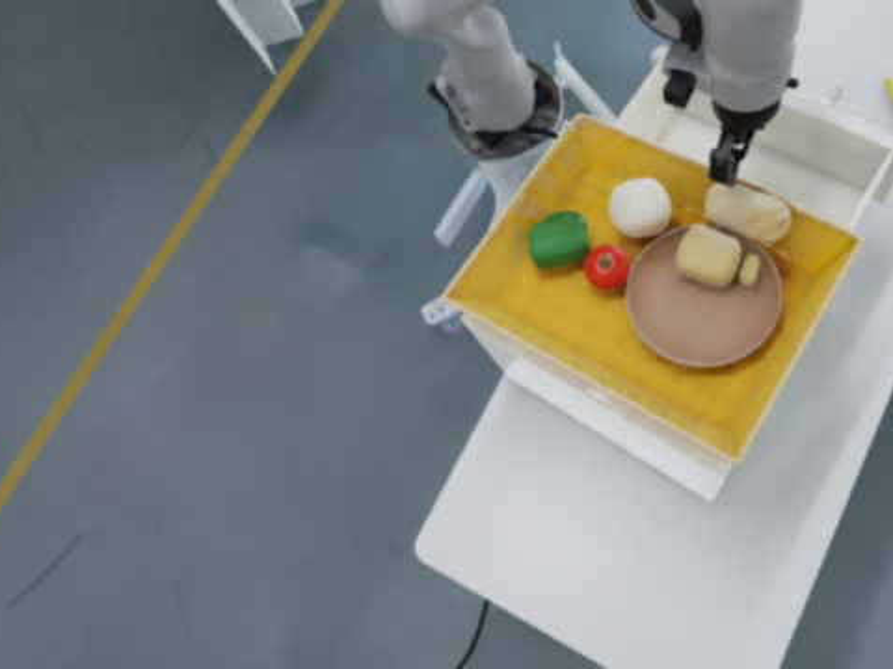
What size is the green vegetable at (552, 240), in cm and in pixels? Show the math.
Actual size ≈ 8.0 cm
Opposite edges: (528, 245), (587, 233)
Size in the image = √((587 − 528)² + (245 − 233)²) = 60 px
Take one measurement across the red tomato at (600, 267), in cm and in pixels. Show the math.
Actual size ≈ 6.0 cm
Opposite edges: (584, 267), (630, 267)
Size in the image = 630 − 584 = 46 px
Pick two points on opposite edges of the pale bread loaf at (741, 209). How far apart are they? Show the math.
Actual size ≈ 11.2 cm
Opposite edges: (707, 196), (790, 228)
Size in the image = √((790 − 707)² + (228 − 196)²) = 89 px
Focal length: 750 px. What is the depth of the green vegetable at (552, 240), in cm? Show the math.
Distance from the camera = focal length × actual size / size in the image = 750 × 8.0 / 60 = 100.0 cm
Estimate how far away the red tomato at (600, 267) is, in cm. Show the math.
Distance from the camera = focal length × actual size / size in the image = 750 × 6.0 / 46 = 97.8 cm
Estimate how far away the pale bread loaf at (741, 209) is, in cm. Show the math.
Distance from the camera = focal length × actual size / size in the image = 750 × 11.2 / 89 = 94.4 cm
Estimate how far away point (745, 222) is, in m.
0.963
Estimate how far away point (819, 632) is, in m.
1.803
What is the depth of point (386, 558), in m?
2.037
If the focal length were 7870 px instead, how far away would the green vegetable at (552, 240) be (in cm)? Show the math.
Distance from the camera = focal length × actual size / size in the image = 7870 × 8.0 / 60 = 1049.3 cm
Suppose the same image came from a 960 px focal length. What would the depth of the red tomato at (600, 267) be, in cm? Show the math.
Distance from the camera = focal length × actual size / size in the image = 960 × 6.0 / 46 = 125.2 cm
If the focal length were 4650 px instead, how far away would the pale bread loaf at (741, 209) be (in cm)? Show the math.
Distance from the camera = focal length × actual size / size in the image = 4650 × 11.2 / 89 = 585.2 cm
